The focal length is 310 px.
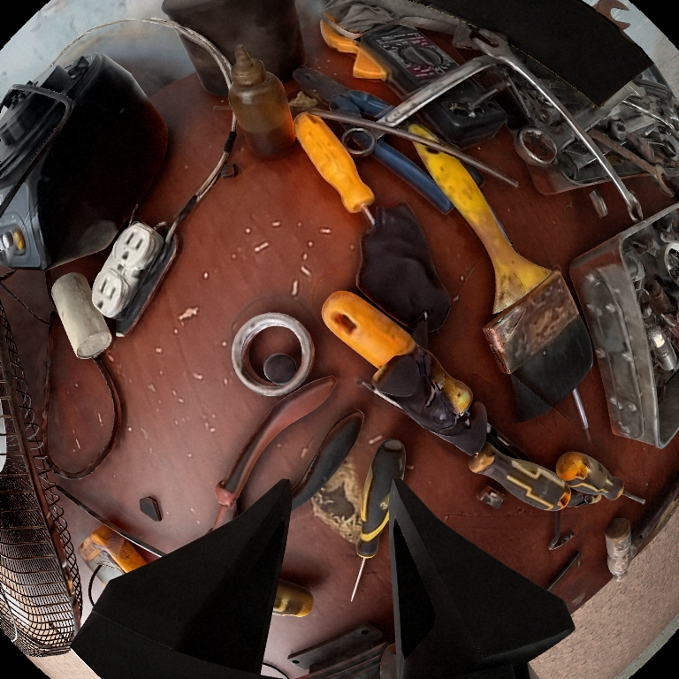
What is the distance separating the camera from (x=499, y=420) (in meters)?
0.179

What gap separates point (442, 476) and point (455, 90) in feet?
0.900

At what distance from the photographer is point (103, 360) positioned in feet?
0.577

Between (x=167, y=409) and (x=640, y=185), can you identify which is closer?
(x=167, y=409)

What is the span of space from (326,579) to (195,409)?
0.487 feet

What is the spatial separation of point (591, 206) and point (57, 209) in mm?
401

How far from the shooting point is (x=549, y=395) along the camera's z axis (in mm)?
168

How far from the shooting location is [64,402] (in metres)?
0.173

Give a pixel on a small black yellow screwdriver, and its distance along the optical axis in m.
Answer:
[370, 503], 0.156 m

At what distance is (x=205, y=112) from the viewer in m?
0.191

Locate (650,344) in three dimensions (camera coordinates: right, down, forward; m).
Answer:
(0.288, 0.005, 0.180)

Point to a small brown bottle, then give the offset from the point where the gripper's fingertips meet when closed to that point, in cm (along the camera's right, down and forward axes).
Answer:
(263,118), offset (-4.6, -18.8, 4.4)

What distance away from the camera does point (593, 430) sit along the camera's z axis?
180 mm

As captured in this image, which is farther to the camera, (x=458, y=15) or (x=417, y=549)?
(x=458, y=15)

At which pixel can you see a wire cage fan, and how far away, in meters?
(26, 459), 0.109 meters

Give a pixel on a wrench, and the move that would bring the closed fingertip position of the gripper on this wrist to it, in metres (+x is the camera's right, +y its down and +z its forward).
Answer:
[565, 140], offset (0.155, -0.193, 0.035)

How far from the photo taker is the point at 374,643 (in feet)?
0.540

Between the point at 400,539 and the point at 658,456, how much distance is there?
0.335 m

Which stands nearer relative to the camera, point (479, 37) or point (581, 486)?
point (479, 37)

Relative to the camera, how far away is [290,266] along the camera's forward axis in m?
0.183

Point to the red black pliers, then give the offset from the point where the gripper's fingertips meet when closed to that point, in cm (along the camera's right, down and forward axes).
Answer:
[304, 399], offset (-1.9, -2.3, 6.1)

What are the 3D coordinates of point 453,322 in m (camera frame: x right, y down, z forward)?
(0.072, -0.011, 0.183)
